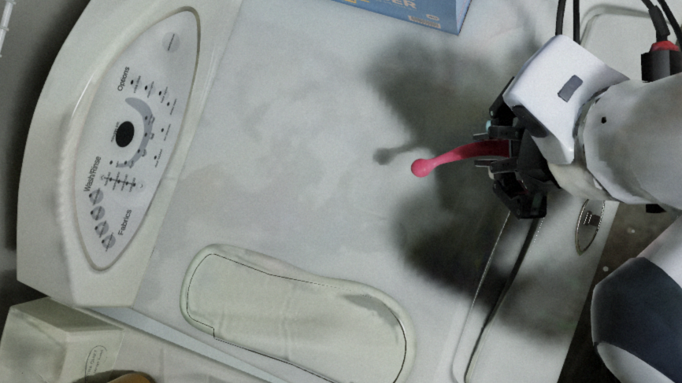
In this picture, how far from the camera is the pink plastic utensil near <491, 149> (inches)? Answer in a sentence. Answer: Along the camera's viewing axis, the pink plastic utensil near <491, 149> is 25.1 inches out.
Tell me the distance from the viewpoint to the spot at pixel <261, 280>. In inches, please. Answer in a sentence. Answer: The spot at pixel <261, 280> appears at a camera distance of 31.5 inches.
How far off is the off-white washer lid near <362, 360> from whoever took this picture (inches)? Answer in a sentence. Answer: The off-white washer lid near <362, 360> appears at a camera distance of 30.4 inches.
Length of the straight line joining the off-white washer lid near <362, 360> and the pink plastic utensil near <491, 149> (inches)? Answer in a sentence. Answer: distance from the off-white washer lid near <362, 360> to the pink plastic utensil near <491, 149> is roughly 12.6 inches
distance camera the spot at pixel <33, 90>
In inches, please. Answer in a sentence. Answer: The range from the camera to the spot at pixel <33, 90> is 42.1 inches.
